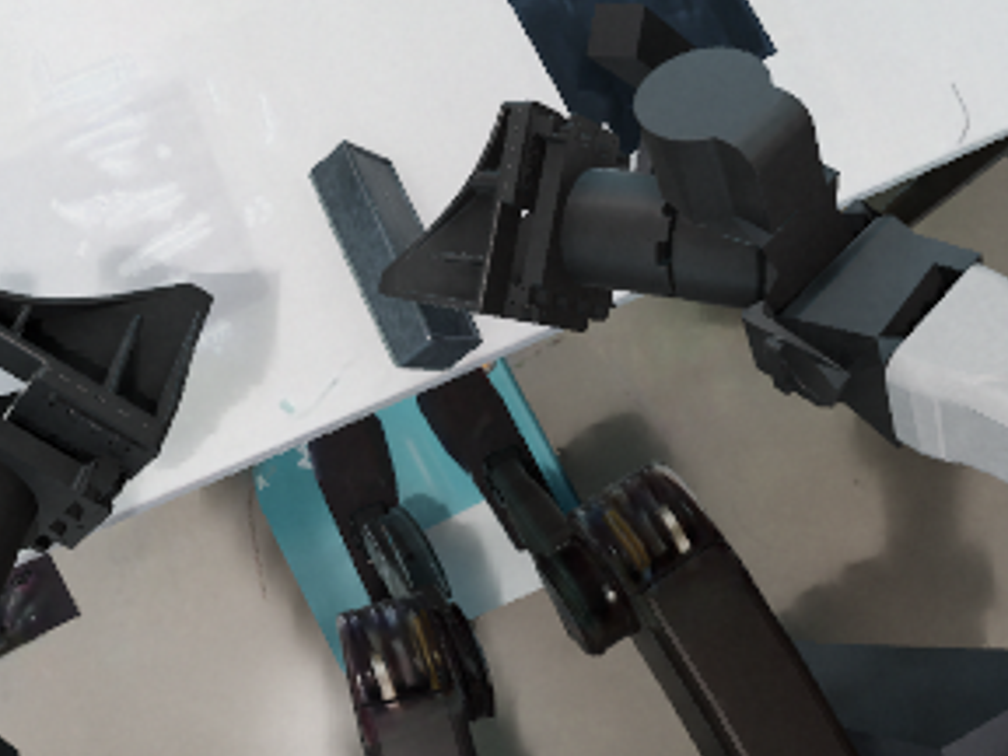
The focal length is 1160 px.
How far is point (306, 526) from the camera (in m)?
1.308
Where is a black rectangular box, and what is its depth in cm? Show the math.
Pixel: (369, 246)
Edge pixels: (332, 147), (447, 370)
Size in the image = √((447 − 332)² + (370 − 147)²) = 251 px
True size ≈ 13.5 cm
Depth = focal length × true size ÷ size in the image = 1160 × 13.5 ÷ 251 = 62.4 cm
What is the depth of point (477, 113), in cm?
68.1
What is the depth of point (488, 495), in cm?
129.8
